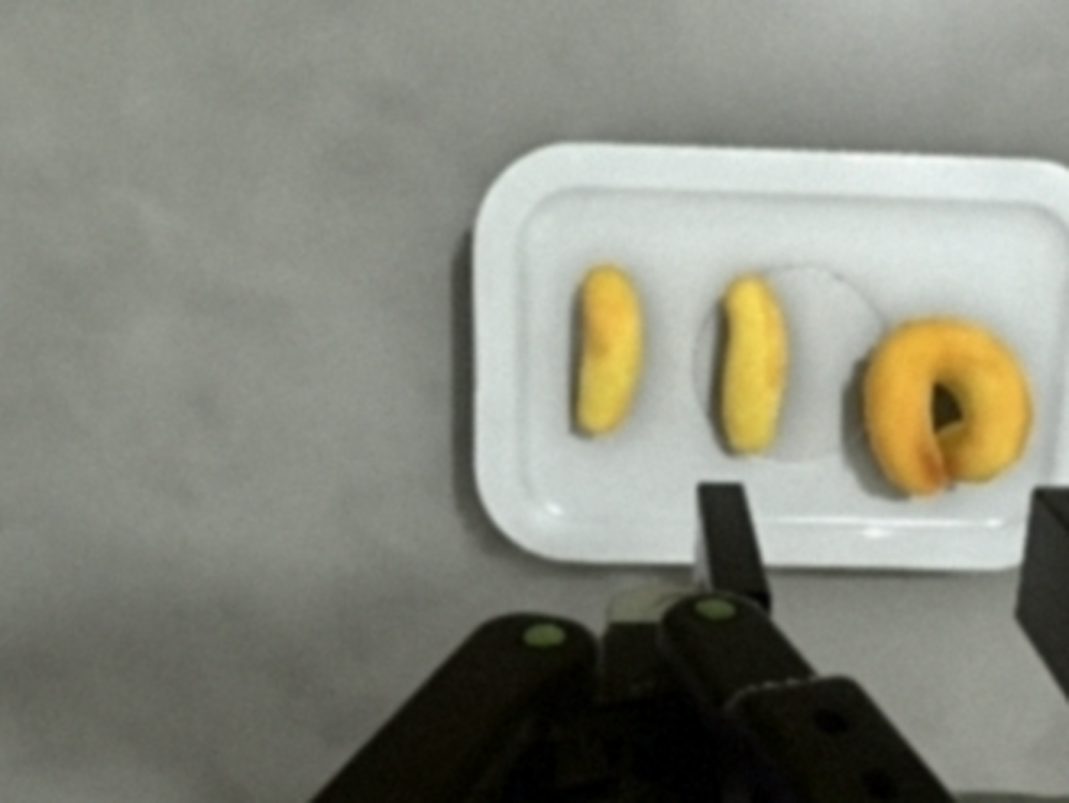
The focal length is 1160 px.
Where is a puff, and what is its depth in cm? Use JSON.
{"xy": [613, 293], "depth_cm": 27.2}
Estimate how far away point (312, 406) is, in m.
0.323
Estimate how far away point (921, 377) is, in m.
0.274
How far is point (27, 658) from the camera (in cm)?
33.9
